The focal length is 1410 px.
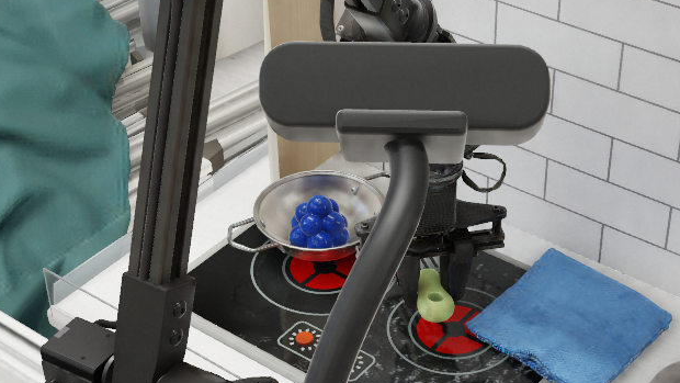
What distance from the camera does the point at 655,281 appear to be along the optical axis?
999 mm

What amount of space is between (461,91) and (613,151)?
0.54m

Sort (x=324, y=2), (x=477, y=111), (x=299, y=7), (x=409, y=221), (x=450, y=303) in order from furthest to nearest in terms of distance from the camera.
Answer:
(x=299, y=7) → (x=450, y=303) → (x=324, y=2) → (x=477, y=111) → (x=409, y=221)

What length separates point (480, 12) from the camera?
981 millimetres

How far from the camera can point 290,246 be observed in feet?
3.25

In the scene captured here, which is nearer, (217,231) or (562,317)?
(562,317)

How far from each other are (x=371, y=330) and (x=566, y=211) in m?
0.17

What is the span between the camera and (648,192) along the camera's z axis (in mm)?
964

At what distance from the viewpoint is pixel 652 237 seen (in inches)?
38.62

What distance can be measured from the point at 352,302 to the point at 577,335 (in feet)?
1.89

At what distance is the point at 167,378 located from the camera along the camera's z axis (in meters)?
0.66

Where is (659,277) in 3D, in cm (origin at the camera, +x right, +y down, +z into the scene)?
(22.6, 6.0, 99.4)

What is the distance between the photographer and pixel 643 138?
3.098 feet

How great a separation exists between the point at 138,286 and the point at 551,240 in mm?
471

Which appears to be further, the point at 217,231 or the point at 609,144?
the point at 217,231

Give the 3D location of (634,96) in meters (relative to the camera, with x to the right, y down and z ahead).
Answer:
(0.195, -0.063, 0.932)

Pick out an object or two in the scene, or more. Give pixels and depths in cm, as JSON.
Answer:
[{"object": "blue cloth", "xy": [577, 346], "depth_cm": 93.6}]

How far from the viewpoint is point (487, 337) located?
3.109ft
